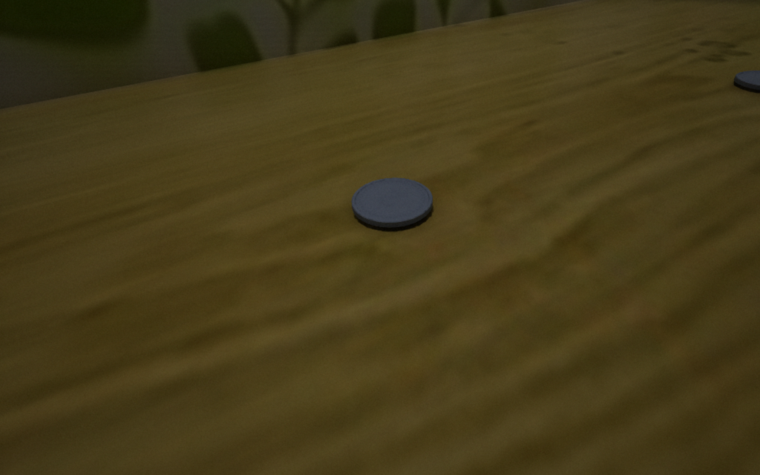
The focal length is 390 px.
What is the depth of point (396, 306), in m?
0.071
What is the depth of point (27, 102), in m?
0.180
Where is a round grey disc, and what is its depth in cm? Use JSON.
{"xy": [407, 201], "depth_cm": 9.4}
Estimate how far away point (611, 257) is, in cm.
7.8
